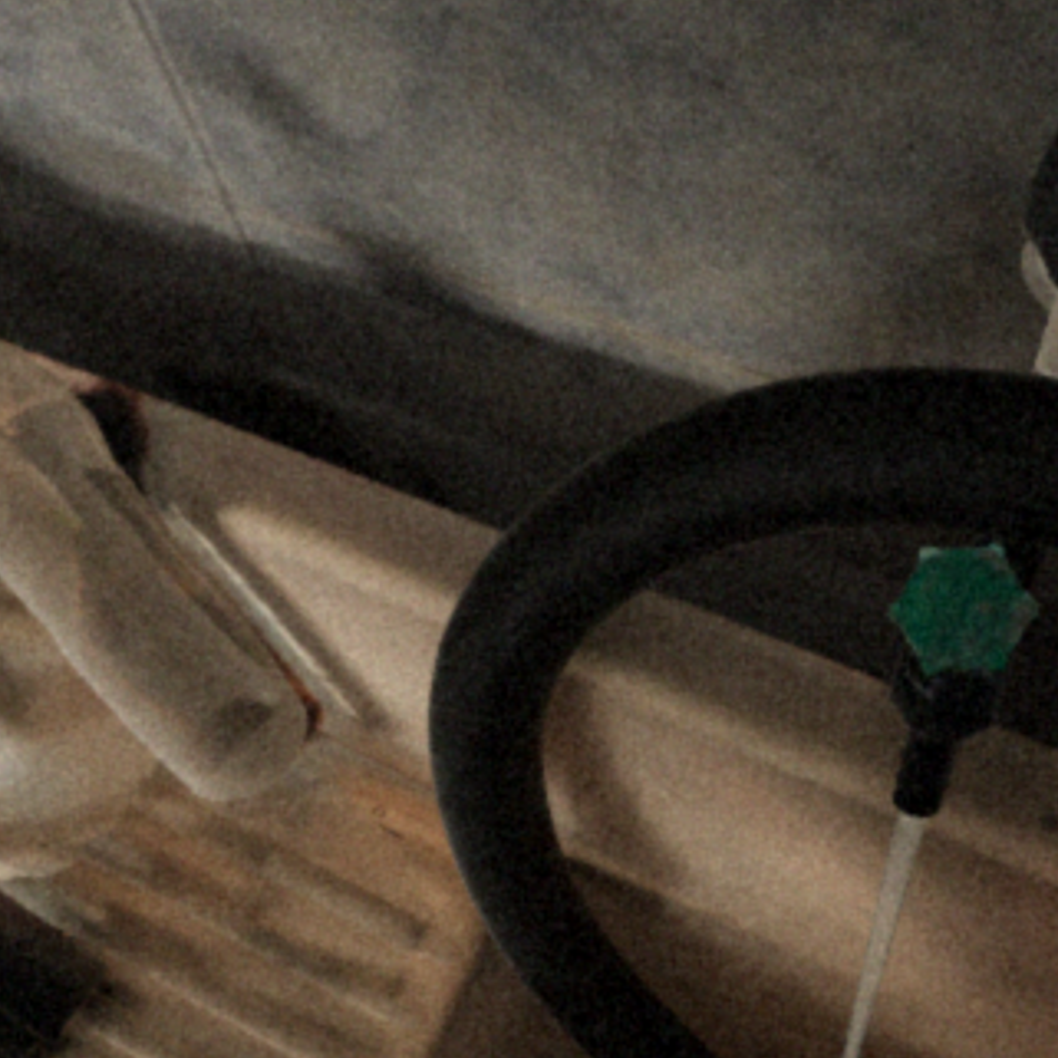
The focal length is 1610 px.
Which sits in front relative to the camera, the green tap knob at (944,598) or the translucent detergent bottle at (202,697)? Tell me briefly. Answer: The green tap knob is closest.
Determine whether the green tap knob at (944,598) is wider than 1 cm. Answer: Yes.
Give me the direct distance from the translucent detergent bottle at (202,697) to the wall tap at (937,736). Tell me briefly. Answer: roughly 29.7 cm
